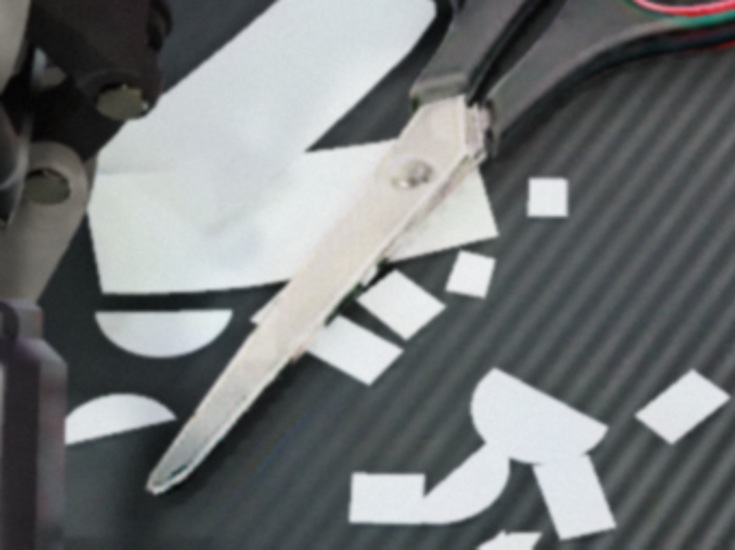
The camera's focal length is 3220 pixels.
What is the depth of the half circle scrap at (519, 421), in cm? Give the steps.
Real size ≈ 2.1 cm
Opposite edges: (472, 397), (581, 454)
Size in pixels = √((581 − 472)² + (454 − 397)²) = 123 px
Distance = focal length × real size / size in pixels = 3220 × 2.1 / 123 = 55.0 cm
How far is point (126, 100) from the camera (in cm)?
48.2
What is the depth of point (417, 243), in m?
0.55
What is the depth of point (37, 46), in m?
0.47
